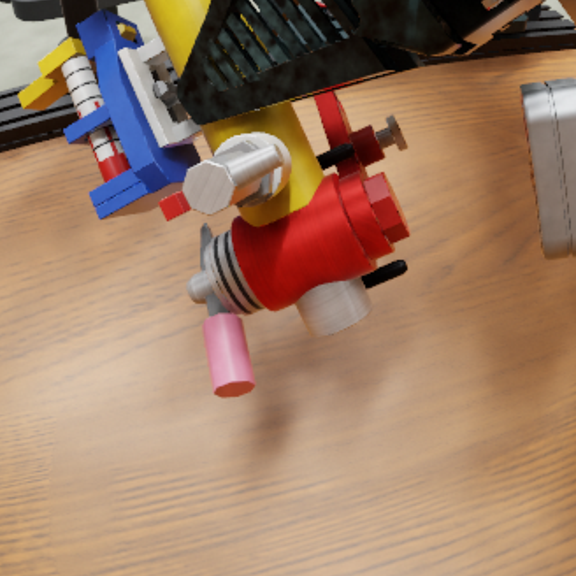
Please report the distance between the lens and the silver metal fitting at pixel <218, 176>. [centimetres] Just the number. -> 12.6
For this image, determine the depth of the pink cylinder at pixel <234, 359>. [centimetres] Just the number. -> 17.8
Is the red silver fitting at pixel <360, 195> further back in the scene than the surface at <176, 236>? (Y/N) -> N
